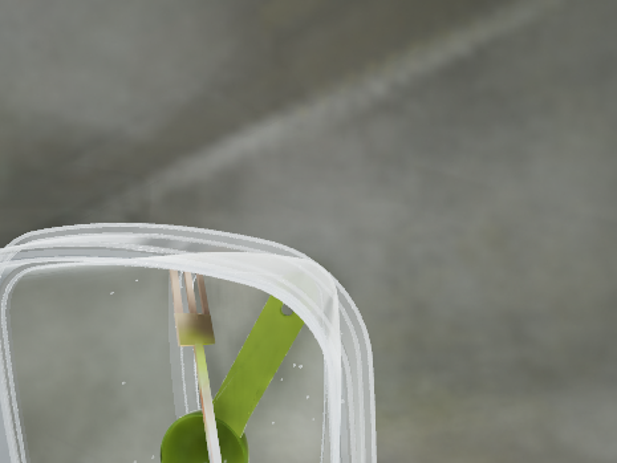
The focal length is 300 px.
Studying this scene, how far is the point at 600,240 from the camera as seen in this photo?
10.3 centimetres

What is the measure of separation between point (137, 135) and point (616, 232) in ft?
0.562

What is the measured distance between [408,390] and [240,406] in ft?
0.246

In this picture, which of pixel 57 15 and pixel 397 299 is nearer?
pixel 57 15

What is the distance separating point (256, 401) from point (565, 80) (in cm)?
16.9

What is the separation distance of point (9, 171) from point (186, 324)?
0.245 feet

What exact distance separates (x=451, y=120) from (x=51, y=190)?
0.514 ft

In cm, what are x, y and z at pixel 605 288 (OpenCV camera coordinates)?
(11.1, 2.2, 10.4)

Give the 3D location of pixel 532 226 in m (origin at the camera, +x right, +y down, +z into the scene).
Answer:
(0.085, -0.001, 0.108)

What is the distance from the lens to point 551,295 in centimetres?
10.9

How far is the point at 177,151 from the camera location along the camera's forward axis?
12.7 cm

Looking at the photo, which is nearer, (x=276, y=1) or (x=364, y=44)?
(x=276, y=1)

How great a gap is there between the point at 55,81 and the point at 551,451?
0.210m

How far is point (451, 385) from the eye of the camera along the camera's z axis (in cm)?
12.4

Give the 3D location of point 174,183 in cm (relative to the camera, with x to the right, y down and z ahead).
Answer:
(-6.2, -2.1, 14.3)

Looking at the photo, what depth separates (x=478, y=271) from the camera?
11.5 centimetres

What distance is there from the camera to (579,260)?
0.105 meters

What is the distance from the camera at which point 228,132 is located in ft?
0.409

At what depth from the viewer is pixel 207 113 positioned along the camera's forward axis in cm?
10.6

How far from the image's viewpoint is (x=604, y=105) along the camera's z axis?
0.098m
